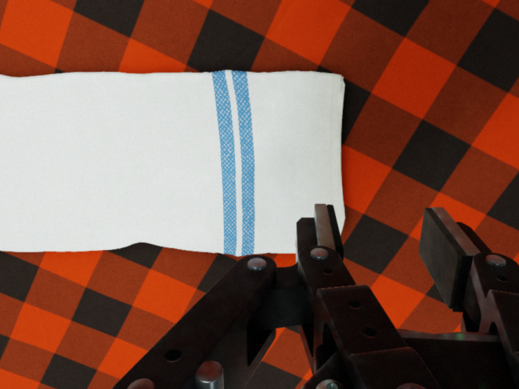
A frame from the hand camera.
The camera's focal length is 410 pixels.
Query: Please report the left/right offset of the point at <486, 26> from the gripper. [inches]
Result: Looks like 3.4in right.
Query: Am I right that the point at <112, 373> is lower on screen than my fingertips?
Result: Yes.
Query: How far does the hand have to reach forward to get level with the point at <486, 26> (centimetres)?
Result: 13.2cm from the fingertips.
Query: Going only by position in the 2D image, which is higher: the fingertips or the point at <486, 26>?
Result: In the 2D image, the point at <486, 26> appears higher than the fingertips.
